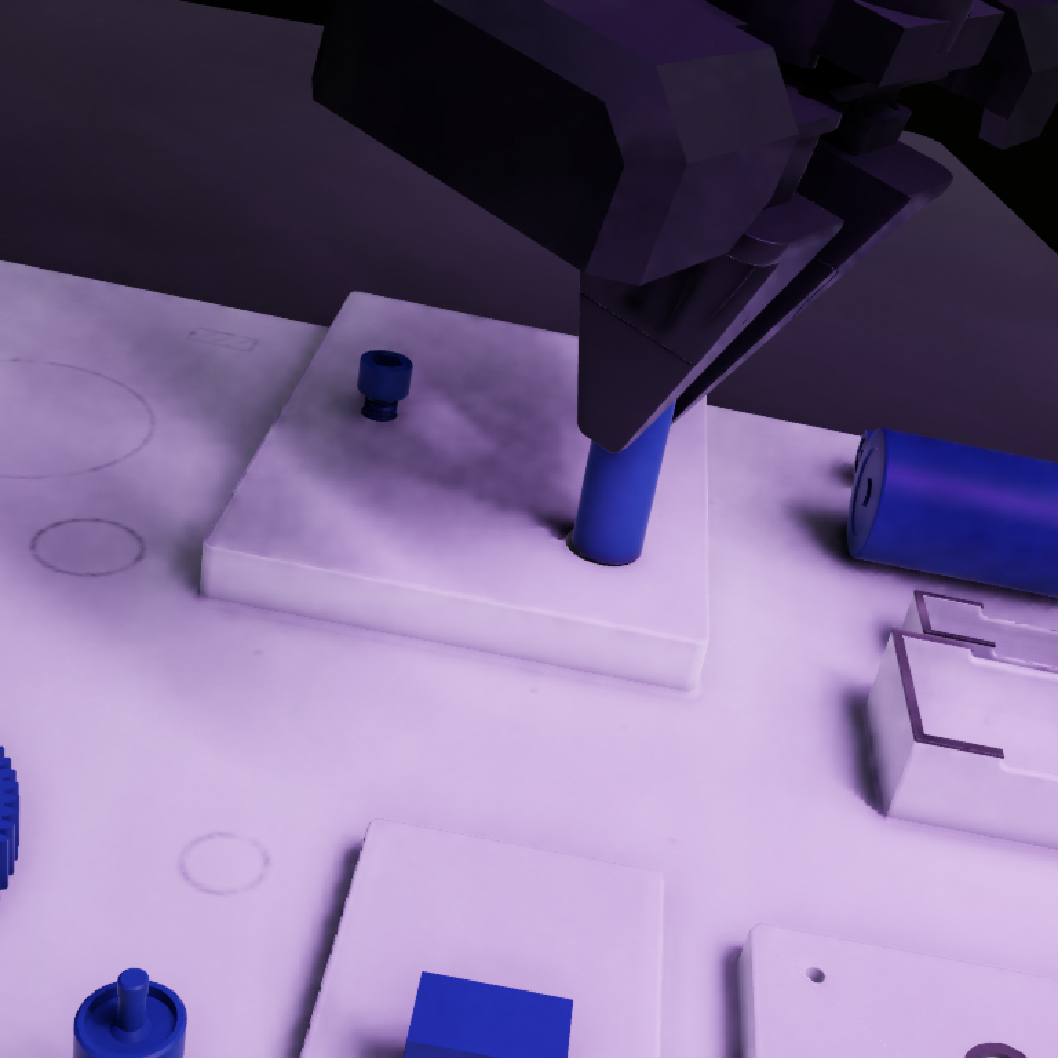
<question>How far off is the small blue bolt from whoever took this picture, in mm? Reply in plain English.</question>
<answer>Its depth is about 358 millimeters.</answer>
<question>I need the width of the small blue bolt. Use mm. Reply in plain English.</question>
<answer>It measures about 13 millimeters.</answer>
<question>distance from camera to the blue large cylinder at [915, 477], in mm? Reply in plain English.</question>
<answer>I'd say 364 millimeters.</answer>
